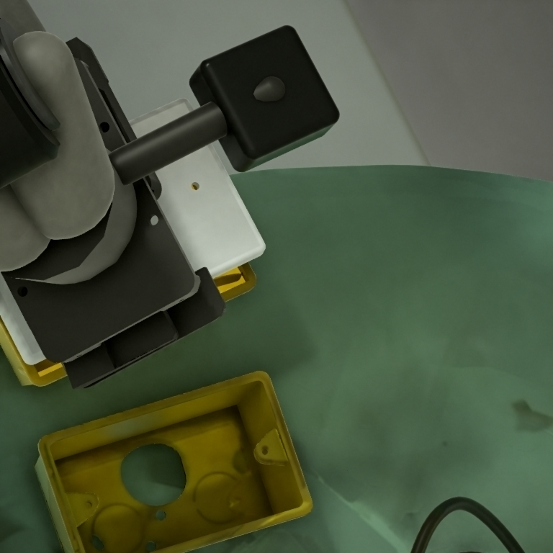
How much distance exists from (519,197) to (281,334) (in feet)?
0.468

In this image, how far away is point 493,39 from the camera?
164.7 cm

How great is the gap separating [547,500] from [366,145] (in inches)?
35.57

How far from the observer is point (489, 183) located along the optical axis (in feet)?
3.259

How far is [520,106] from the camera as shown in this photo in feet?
5.415

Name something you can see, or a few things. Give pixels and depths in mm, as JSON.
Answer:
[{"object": "open yellow electrical box", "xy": [237, 415], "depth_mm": 928}]

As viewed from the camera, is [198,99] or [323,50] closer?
[198,99]

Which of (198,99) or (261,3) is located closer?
(198,99)

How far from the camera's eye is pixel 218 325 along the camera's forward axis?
0.940m

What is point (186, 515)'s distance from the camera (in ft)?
2.985

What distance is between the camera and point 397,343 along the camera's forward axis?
959 mm

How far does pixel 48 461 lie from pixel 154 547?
77mm

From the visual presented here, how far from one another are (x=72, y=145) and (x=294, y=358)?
0.283 m

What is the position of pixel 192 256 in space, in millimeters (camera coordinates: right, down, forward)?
(-36, -8, 868)

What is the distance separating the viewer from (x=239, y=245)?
0.874 meters

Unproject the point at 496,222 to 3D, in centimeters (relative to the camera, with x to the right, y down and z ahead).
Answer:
(10.7, -2.6, 98.9)

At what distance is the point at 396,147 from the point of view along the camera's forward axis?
1838 mm

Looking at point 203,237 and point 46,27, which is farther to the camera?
point 46,27
